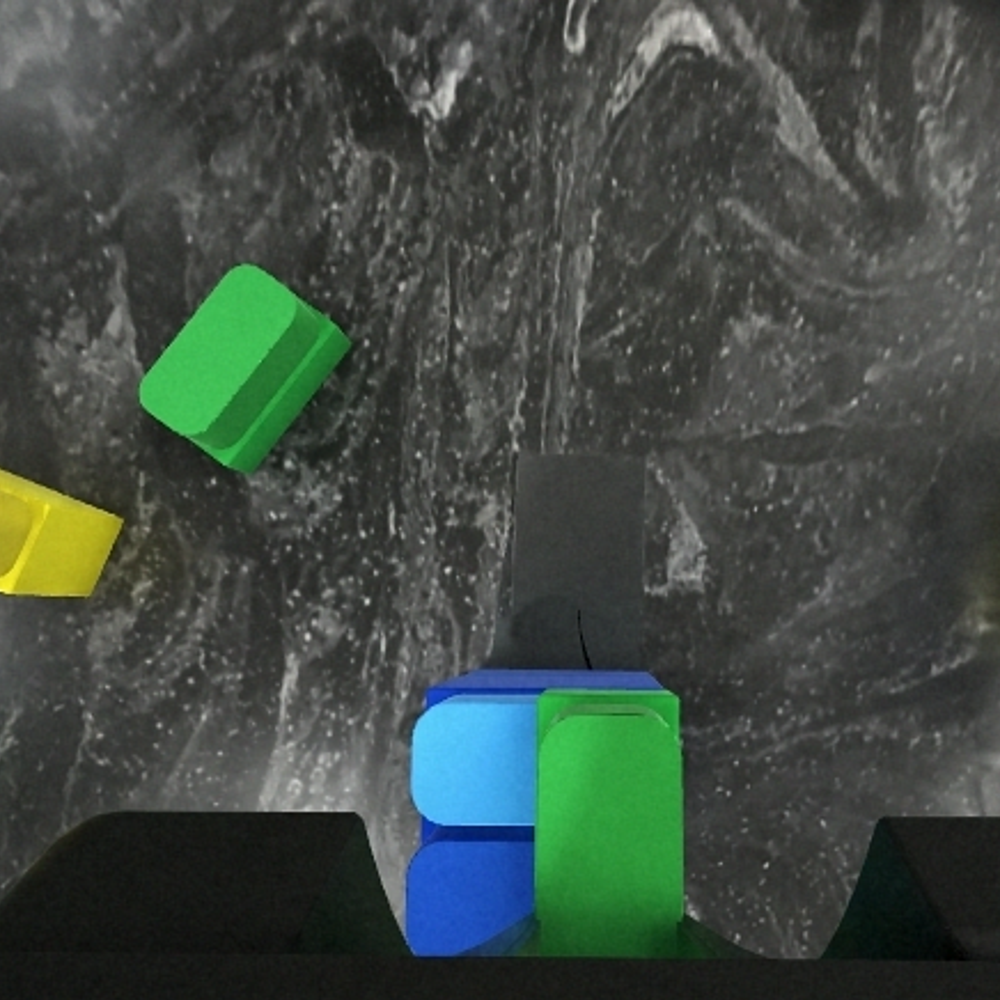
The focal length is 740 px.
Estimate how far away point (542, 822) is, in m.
0.14
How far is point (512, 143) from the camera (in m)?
0.29
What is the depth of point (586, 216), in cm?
28.4
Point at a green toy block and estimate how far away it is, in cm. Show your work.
Location: (608, 794)
Opposite edges: (534, 823), (682, 823)
Apparent size = 682 - 534 = 148 px
Physical size: about 2.8 cm
Depth = focal length * physical size / apparent size = 740 * 2.8 / 148 = 14.0 cm
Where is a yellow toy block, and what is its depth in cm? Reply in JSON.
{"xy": [10, 547], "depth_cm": 23.2}
